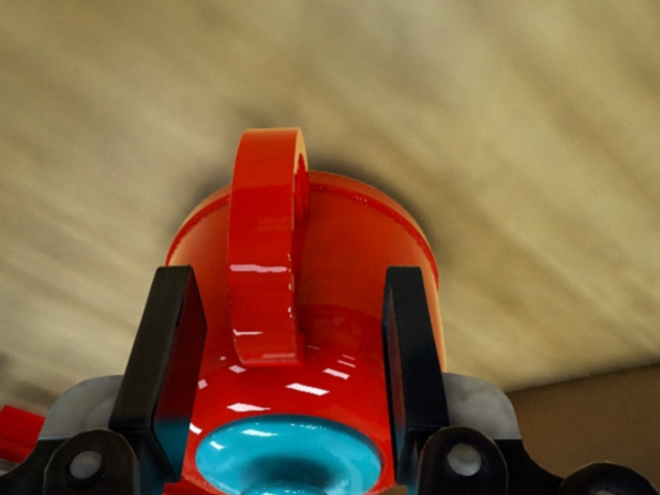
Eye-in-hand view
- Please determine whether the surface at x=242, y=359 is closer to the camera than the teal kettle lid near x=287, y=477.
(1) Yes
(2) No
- (1) Yes
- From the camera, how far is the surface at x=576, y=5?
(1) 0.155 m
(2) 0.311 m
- (1) 0.155 m
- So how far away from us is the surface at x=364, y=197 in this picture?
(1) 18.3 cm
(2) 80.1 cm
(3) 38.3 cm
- (1) 18.3 cm
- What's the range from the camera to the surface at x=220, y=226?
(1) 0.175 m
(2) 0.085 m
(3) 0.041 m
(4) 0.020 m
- (1) 0.175 m
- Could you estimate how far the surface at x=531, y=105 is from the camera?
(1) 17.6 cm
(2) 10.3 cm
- (1) 17.6 cm
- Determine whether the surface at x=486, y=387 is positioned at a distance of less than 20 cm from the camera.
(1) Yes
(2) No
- (1) Yes
